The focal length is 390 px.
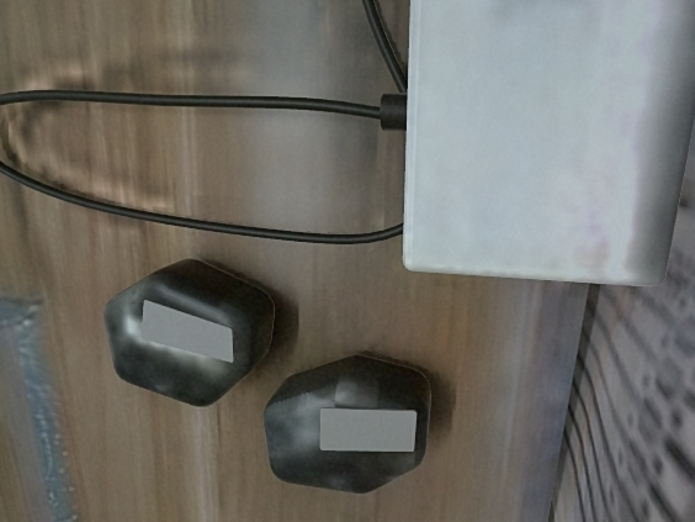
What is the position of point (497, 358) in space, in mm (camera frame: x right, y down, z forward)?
(65, 41, 164)

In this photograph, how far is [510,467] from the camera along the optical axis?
0.177m

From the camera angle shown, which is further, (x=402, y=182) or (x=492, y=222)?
(x=402, y=182)

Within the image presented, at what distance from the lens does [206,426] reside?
21.7cm

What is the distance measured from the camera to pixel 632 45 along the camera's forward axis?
3.23 inches

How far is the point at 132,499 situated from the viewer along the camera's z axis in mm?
247

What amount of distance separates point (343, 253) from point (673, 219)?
11.5 centimetres

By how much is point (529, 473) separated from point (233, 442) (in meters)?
0.145

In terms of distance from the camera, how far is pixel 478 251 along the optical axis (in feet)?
0.346

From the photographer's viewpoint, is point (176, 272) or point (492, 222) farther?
point (176, 272)

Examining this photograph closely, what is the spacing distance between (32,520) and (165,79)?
0.284m

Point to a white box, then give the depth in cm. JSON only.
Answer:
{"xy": [571, 46], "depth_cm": 8.5}

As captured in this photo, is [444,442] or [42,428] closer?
[444,442]

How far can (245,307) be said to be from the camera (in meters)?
0.162

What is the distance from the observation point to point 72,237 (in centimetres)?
20.3

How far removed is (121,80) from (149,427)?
6.89 inches

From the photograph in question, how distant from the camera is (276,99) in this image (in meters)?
0.140

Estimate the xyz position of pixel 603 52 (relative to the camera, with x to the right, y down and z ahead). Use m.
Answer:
(0.062, -0.051, 0.084)
